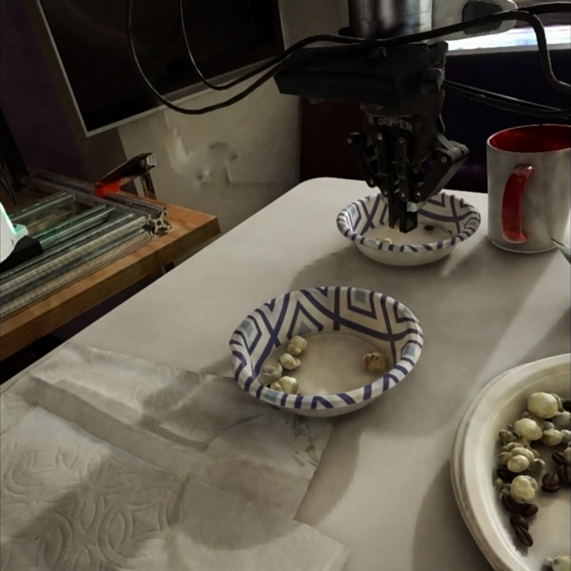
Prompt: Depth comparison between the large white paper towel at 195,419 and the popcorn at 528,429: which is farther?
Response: The large white paper towel sits farther back.

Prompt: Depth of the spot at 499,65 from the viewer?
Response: Close to 41.1 inches.

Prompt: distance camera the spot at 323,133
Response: I'd estimate 51.6 inches.

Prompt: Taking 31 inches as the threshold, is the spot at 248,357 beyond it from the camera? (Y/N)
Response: N

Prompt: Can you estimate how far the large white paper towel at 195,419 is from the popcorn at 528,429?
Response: That's roughly 9.0 inches.

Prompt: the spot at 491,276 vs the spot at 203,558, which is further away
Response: The spot at 491,276 sits farther back.

